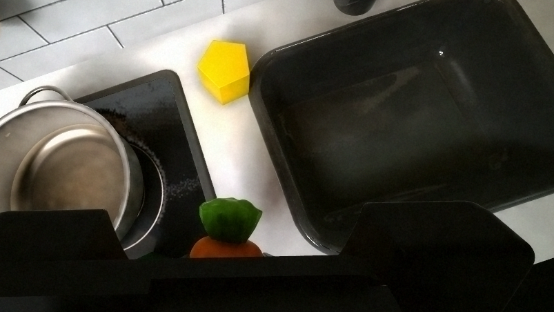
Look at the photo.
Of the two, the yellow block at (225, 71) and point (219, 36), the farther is point (219, 36).
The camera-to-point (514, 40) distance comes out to 29.9 cm.
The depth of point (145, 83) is 24.8 cm.
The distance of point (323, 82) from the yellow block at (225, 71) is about 13.9 cm.
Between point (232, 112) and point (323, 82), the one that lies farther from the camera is point (323, 82).
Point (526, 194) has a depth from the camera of 26.5 cm.
